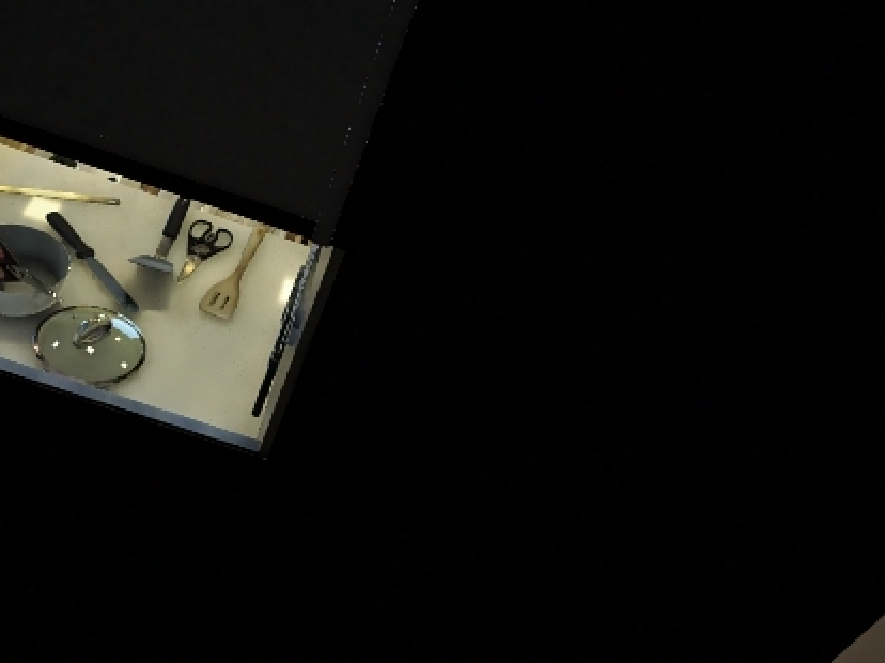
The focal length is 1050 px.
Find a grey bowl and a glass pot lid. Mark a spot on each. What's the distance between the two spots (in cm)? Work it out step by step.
Grey bowl: at (13, 300), depth ≈ 168.5 cm
Glass pot lid: at (99, 338), depth ≈ 171.2 cm
Difference in the image plane ≈ 14.7 cm
Depth difference = 171.2 - 168.5 = 2.7 cm
Straight-line distance = √(difference in the image plane² + depth difference²) = √(14.7² + 2.7²) = 14.9 cm
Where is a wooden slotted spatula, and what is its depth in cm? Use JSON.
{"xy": [257, 234], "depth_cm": 206.1}
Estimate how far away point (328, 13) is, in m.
1.091
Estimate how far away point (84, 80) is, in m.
1.187
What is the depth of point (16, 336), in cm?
170.0
